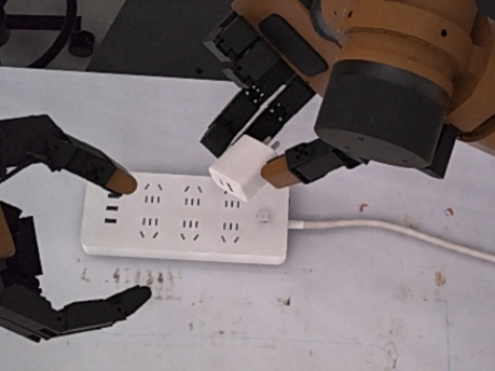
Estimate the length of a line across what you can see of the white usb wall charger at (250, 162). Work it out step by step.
Actual size ~ 5.6 cm
Opposite edges: (224, 189), (267, 146)
Size in the image = sqrt((267 - 224)**2 + (189 - 146)**2) = 61 px
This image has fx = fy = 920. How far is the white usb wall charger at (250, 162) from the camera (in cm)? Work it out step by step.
Distance = focal length * actual size / size in the image = 920 * 5.6 / 61 = 84.5 cm
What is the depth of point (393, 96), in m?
0.547
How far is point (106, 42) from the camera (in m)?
1.368
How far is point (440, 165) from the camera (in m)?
0.600
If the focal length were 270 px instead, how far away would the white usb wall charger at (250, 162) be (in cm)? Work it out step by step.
Distance = focal length * actual size / size in the image = 270 * 5.6 / 61 = 24.8 cm
